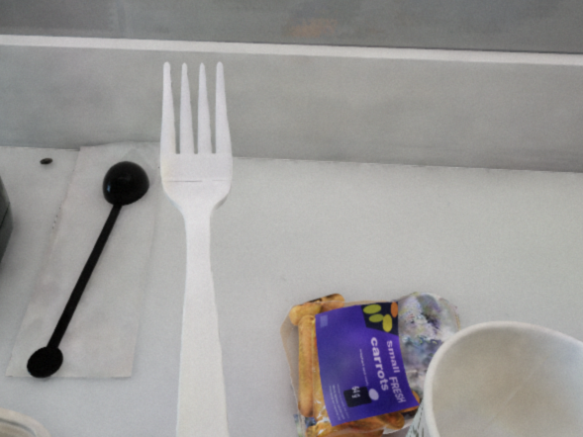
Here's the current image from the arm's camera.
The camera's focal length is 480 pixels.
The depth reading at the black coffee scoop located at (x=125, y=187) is 388 mm.
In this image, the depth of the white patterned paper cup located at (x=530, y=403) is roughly 232 mm.
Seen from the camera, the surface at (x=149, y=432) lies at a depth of 265 mm.
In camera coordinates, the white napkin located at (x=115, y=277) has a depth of 339 mm.
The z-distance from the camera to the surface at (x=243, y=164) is 453 mm.
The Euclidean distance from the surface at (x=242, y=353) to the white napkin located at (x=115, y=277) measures 113 mm.
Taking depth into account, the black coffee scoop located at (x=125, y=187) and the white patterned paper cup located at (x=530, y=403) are 313 mm apart.
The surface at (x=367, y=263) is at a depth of 381 mm.
